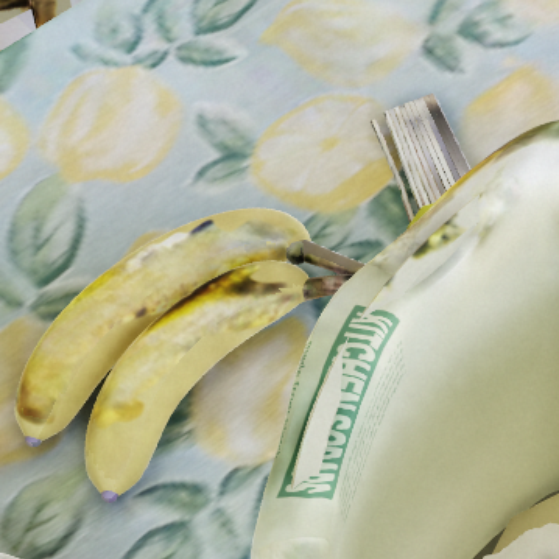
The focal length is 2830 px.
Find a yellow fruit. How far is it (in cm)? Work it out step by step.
Position in the image: (178, 305)
Opposite edges: (112, 266), (210, 368)
Size in pixels = sqrt((210 - 112)^2 + (368 - 266)^2) = 141 px
True size: about 7.1 cm
Distance = focal length * true size / size in pixels = 2830 * 7.1 / 141 = 142.5 cm
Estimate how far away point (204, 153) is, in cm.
145.6
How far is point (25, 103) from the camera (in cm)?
147.3
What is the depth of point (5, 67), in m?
1.49
